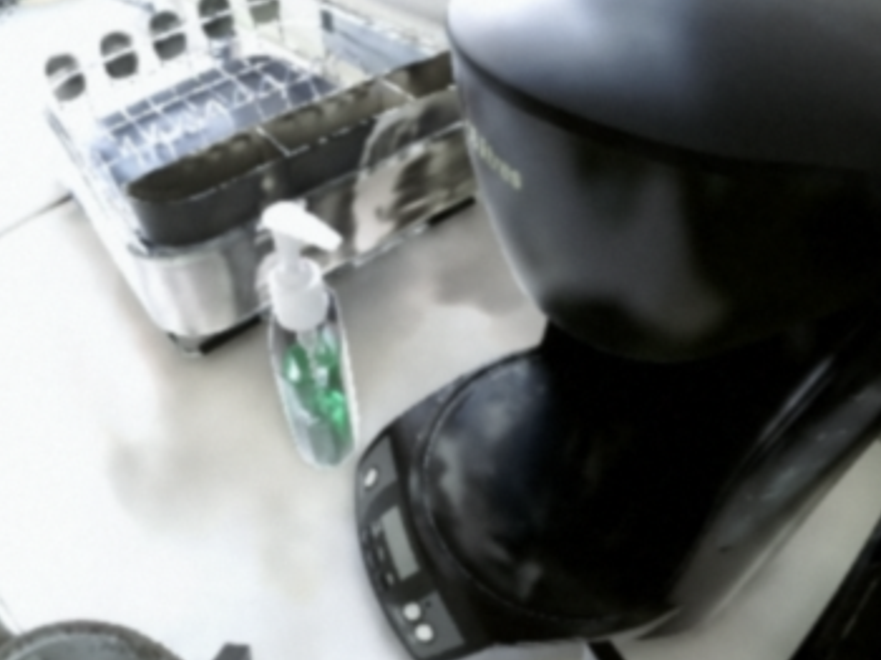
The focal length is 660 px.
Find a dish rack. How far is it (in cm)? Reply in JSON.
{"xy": [210, 283], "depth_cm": 38.8}
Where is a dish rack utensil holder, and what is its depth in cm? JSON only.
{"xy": [232, 172], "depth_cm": 42.2}
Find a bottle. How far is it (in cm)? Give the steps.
Pixel: (320, 376)
Endpoints: (279, 385), (349, 371)
Span in the image = √((349 - 279)² + (385 - 371)²) = 71 px
Actual span ≈ 3.9 cm
Depth = focal length × actual span / span in the image = 660 × 3.9 / 71 = 36.3 cm
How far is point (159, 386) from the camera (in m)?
0.455
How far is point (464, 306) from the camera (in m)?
0.502
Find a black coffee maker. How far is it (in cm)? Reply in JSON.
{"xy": [841, 217], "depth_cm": 12.2}
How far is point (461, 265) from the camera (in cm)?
53.1
